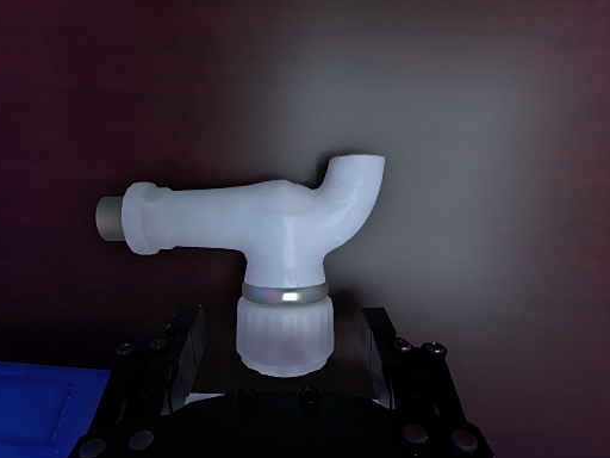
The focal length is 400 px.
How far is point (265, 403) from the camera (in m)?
0.098
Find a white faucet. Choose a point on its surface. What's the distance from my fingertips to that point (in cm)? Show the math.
Where the fingertips would meet: pixel (282, 323), depth: about 15.6 cm
White faucet: pixel (279, 253), depth: about 14.1 cm
Ahead = object depth - fingertip depth = 14.1 - 15.6 = -1.5 cm
Right of the fingertips: about -0.1 cm
Down from the fingertips: about -2.7 cm
Distance = sqrt(ahead^2 + right^2 + down^2) = sqrt((-1.5)^2 + (-0.1)^2 + (-2.7)^2) = 3.1 cm
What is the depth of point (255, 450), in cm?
8.6
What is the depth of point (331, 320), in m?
0.153
